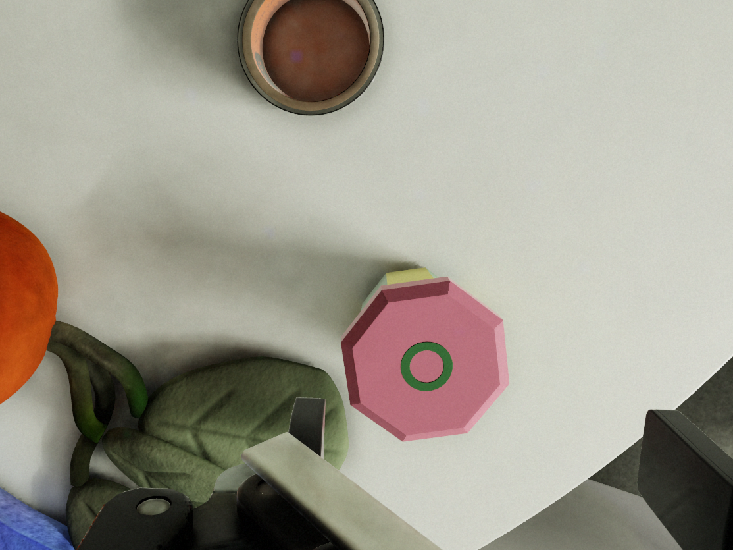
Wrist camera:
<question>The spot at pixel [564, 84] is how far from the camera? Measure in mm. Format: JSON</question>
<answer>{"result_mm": 242}</answer>
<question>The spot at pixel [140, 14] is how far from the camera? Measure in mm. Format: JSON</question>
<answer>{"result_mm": 234}</answer>
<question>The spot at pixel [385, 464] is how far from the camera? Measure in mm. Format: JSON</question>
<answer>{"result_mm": 274}</answer>
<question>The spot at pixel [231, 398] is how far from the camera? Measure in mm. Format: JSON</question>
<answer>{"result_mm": 249}</answer>
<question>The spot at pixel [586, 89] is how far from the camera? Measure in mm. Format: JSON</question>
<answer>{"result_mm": 242}</answer>
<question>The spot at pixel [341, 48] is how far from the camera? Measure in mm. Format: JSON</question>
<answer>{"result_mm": 238}</answer>
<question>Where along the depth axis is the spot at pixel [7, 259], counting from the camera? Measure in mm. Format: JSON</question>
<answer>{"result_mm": 206}</answer>
